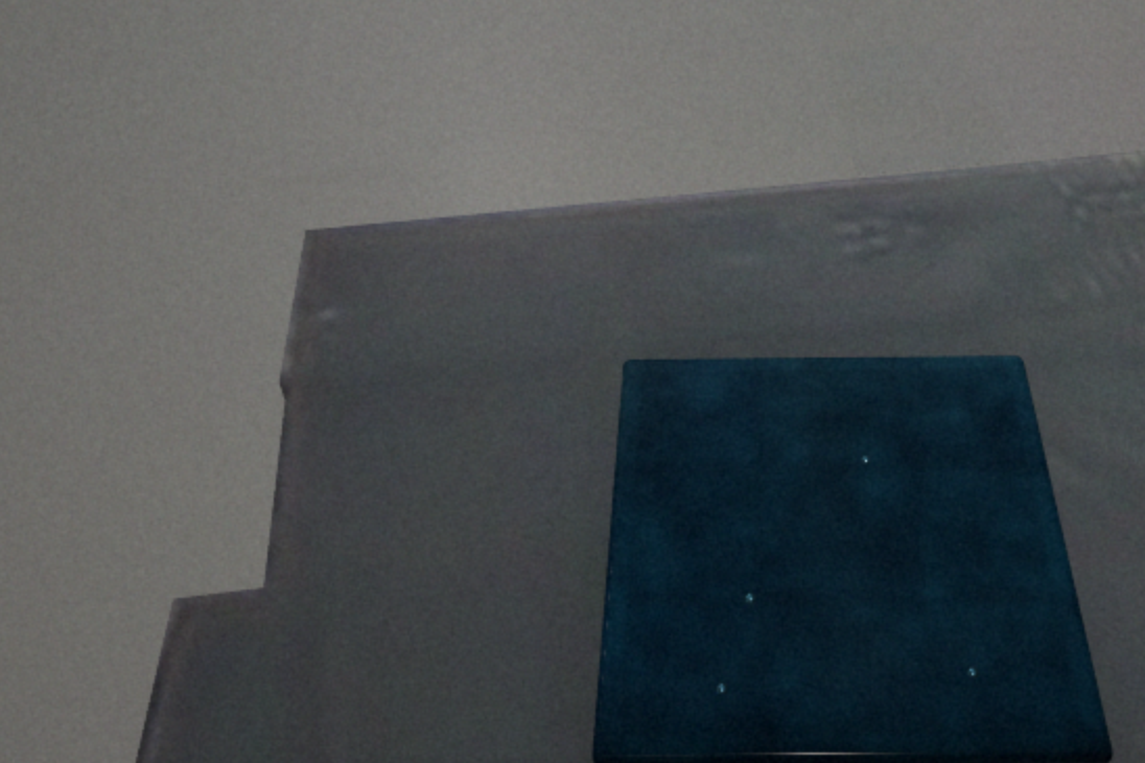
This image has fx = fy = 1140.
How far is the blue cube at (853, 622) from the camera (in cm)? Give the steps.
Actual size ≈ 5.8 cm
Endpoints: (602, 622), (1083, 622)
Size in pixels = 1083 - 602 = 481 px
Distance from the camera = focal length · actual size / size in pixels = 1140 · 5.8 / 481 = 13.7 cm
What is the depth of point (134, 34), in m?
0.324
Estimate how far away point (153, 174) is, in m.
0.283
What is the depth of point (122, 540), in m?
0.213
